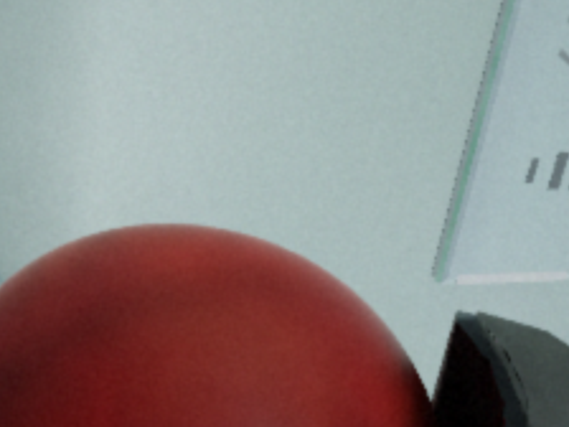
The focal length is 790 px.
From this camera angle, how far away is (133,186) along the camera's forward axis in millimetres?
219

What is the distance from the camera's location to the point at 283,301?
9.5cm

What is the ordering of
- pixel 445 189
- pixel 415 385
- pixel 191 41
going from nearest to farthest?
pixel 415 385, pixel 191 41, pixel 445 189

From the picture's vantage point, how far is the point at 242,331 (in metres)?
0.09

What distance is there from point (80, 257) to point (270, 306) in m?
0.03

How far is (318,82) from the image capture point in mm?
236

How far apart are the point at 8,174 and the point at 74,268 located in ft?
0.38

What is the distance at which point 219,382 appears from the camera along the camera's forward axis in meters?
0.08

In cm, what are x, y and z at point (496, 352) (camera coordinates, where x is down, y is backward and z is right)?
(1.6, -9.5, 2.4)

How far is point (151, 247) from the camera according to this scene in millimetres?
100

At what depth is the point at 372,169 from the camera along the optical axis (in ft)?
0.84

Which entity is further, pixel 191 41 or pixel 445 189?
pixel 445 189

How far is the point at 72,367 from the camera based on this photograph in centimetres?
8.5

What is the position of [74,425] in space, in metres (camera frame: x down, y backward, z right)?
(0.023, -0.081, -0.022)

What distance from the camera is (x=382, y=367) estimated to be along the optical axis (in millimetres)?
97

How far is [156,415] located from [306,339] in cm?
2.0

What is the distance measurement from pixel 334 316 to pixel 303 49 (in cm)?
14.4

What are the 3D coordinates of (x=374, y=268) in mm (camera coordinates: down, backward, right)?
(18, -270, 29)

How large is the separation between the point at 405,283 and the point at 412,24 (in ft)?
0.28

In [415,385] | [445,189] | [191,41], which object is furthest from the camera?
[445,189]

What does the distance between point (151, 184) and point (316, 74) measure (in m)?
0.06
